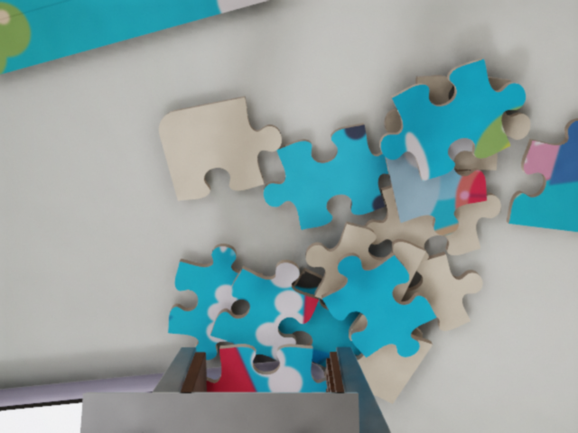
In this image, the depth of the spot at pixel (x=227, y=15) is roughly 17.1 cm.
The scene depth at the spot at pixel (x=531, y=341) is 21.2 cm.
The z-distance from the camera to the spot at pixel (x=463, y=193) is 18.6 cm.
